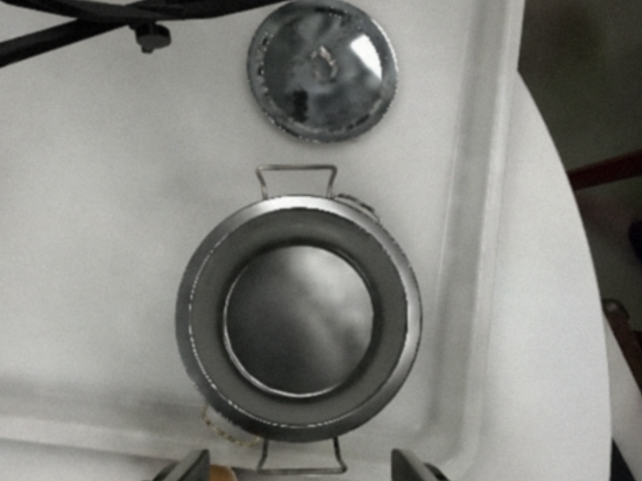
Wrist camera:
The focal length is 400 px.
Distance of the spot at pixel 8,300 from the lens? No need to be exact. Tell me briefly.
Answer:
The camera is 9 in from the spot at pixel 8,300.
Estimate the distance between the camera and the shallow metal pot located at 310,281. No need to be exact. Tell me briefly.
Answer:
Around 8 in.
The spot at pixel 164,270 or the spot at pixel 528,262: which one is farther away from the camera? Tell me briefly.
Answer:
The spot at pixel 528,262 is the more distant one.
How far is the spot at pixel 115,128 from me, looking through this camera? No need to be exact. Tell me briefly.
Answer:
Approximately 10 in.
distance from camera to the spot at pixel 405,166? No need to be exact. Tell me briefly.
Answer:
Its depth is about 11 in.
